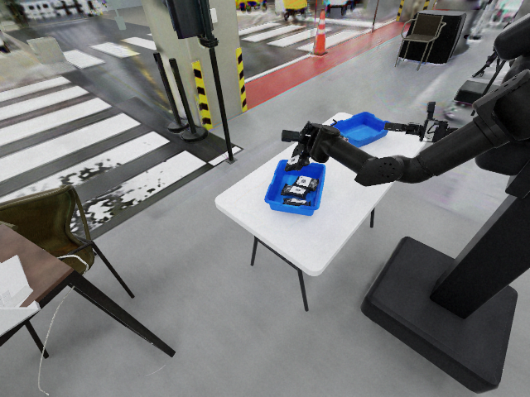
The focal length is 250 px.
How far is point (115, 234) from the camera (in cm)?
203.8
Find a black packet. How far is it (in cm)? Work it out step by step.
Location: (302, 180)
Opposite edges: (294, 182), (317, 185)
Apparent size = √((317 - 294)² + (185 - 182)²) = 23 px
True size ≈ 11.6 cm
Distance from the camera = focal length × true size / apparent size = 250 × 11.6 / 23 = 126.1 cm
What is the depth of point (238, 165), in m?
2.659
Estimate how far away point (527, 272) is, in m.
1.653
